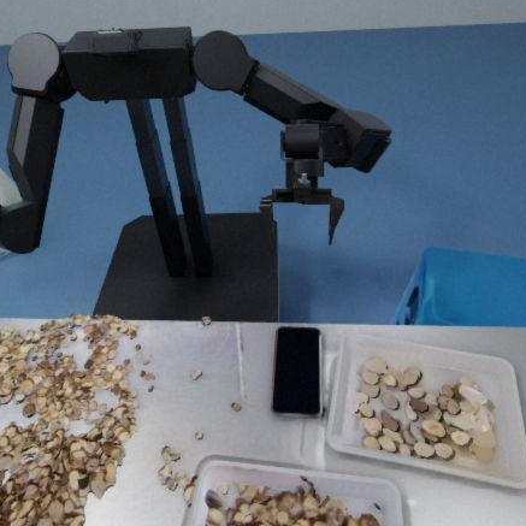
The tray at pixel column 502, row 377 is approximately 27.3 cm in width.
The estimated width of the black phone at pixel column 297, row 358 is 7.8 cm.
